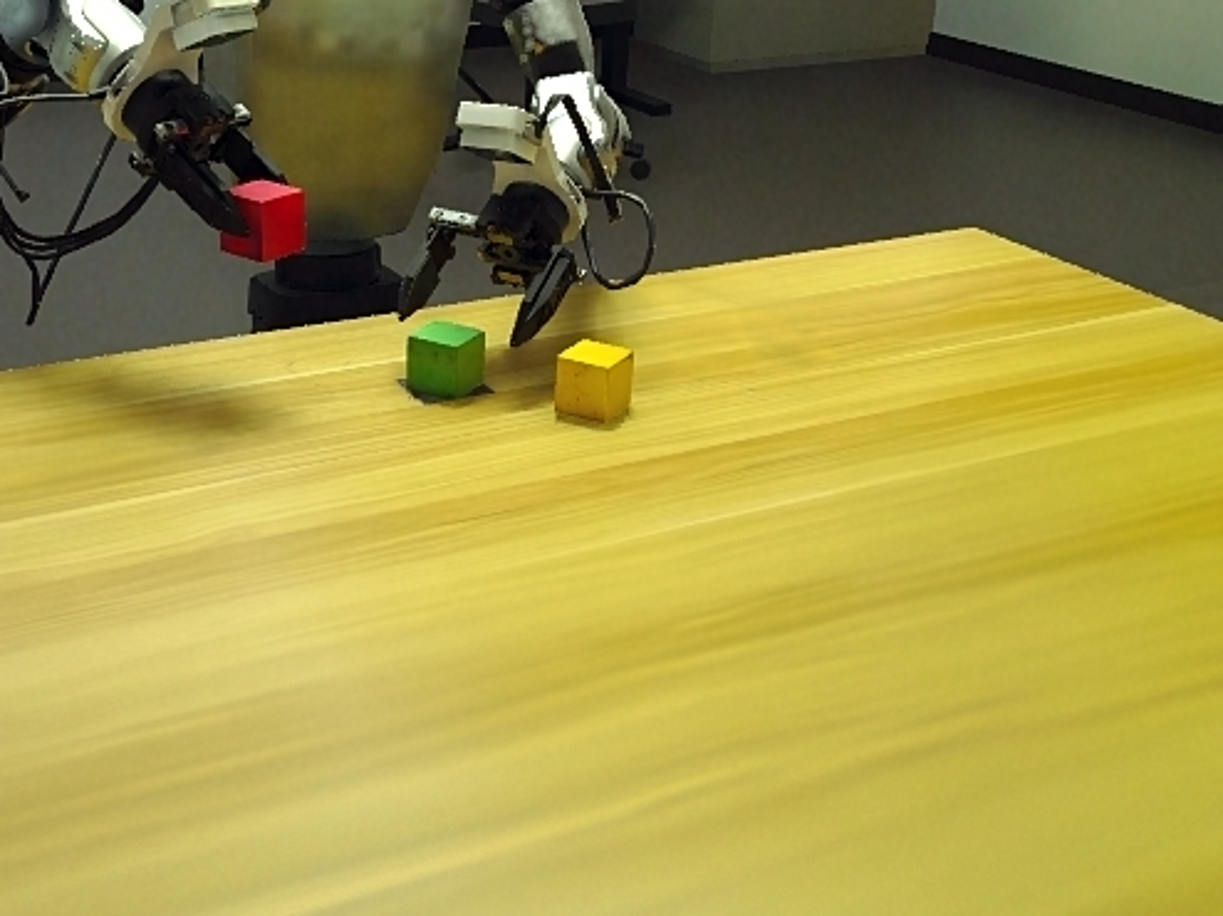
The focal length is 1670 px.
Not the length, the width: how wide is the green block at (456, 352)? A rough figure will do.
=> about 2 in
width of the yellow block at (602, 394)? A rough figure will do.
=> about 2 in
